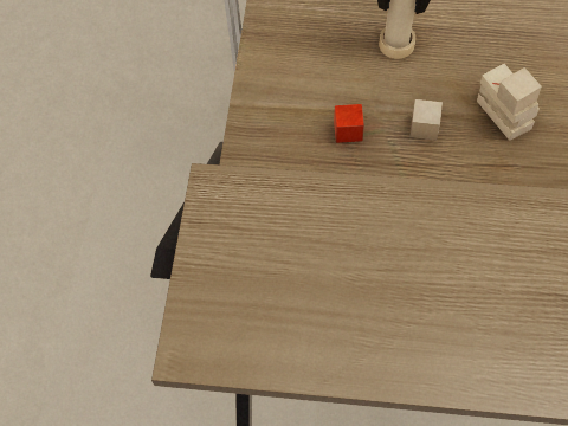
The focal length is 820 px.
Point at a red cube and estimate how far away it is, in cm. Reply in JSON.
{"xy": [348, 133], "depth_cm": 87.8}
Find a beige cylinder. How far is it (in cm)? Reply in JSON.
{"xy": [399, 39], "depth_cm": 92.5}
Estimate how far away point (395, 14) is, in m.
0.892
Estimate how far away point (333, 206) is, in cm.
70.4
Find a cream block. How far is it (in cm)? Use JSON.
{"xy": [427, 129], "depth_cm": 87.5}
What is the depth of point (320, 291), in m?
0.667
